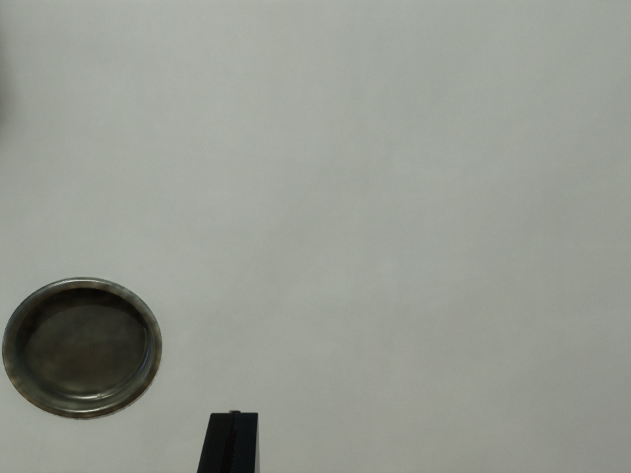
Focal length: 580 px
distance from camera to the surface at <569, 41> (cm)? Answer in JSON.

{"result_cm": 25.8}

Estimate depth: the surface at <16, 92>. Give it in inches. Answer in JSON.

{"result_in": 8.0}

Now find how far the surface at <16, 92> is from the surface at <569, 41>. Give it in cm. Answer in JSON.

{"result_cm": 22.5}

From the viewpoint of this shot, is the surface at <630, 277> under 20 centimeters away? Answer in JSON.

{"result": false}

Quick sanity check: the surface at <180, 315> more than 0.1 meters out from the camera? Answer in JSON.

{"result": true}

